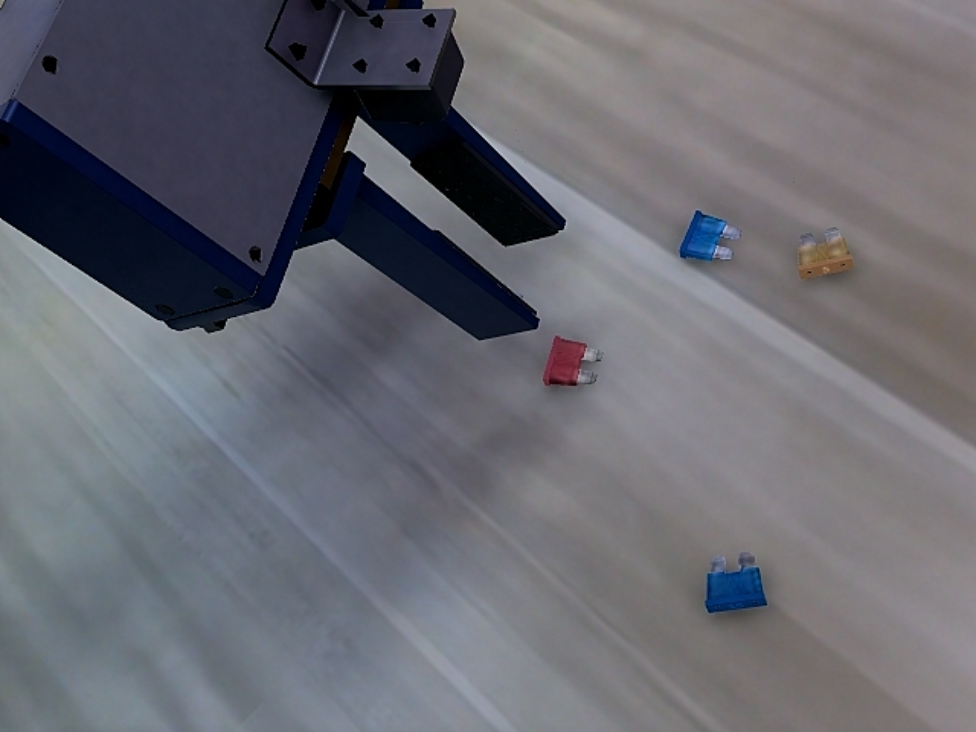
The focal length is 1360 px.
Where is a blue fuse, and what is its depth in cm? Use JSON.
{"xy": [740, 584], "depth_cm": 43.5}
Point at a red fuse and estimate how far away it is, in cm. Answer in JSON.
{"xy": [565, 359], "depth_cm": 50.1}
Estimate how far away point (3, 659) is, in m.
0.523
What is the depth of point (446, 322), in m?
0.532
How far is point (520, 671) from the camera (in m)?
0.449
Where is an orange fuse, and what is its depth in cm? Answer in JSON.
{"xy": [819, 253], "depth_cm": 48.7}
